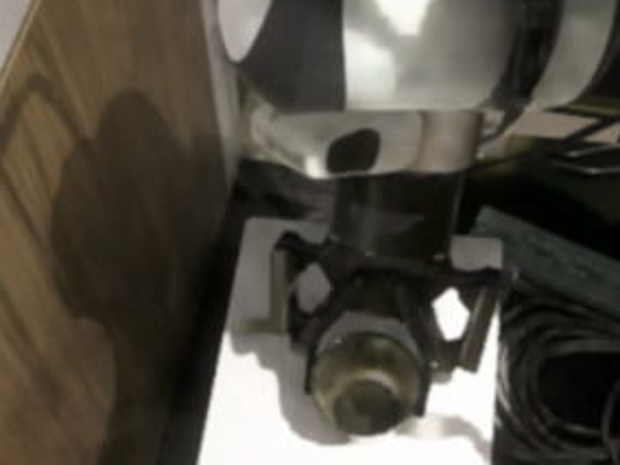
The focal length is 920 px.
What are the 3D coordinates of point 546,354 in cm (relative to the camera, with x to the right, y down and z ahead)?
(18.0, 9.3, 70.2)

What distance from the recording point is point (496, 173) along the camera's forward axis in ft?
2.642

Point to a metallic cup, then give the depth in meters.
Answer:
(378, 398), 0.647 meters

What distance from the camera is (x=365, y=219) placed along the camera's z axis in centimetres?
52.7

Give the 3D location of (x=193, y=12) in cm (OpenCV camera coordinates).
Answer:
(-15.3, -28.6, 121.2)

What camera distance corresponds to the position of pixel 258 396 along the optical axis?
657 mm

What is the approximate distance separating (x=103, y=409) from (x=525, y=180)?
587 mm

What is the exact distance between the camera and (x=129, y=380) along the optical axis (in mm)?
1198

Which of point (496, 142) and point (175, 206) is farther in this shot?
point (175, 206)

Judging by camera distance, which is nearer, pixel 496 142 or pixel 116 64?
pixel 496 142

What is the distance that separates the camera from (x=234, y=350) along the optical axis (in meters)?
0.676

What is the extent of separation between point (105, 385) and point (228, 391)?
0.475 meters

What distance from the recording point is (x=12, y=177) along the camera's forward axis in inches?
28.98

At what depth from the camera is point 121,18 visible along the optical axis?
0.937 meters

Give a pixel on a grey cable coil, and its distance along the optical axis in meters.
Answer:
(559, 444), 0.653 meters

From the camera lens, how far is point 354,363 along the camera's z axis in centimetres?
63.7

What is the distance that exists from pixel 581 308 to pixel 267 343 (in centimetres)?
24.1

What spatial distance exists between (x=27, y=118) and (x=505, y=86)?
467 millimetres
